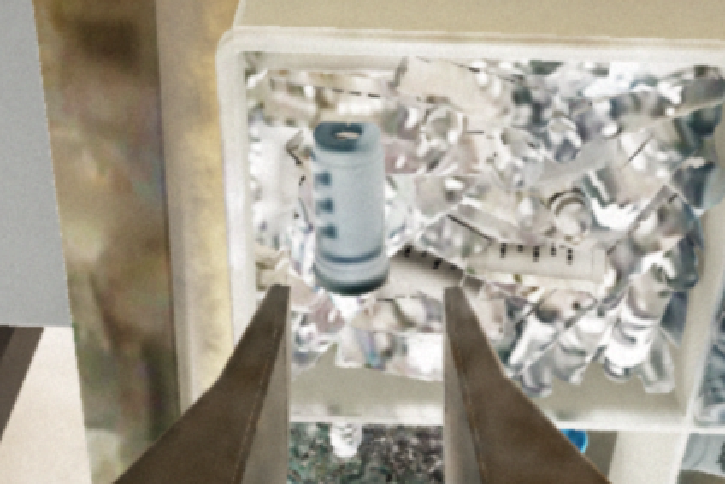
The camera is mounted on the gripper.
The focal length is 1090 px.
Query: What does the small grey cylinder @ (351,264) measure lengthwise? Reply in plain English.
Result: The longest measurement of the small grey cylinder @ (351,264) is around 3.1 centimetres.
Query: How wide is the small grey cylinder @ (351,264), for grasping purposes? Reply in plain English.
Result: The small grey cylinder @ (351,264) measures 1.2 centimetres across.
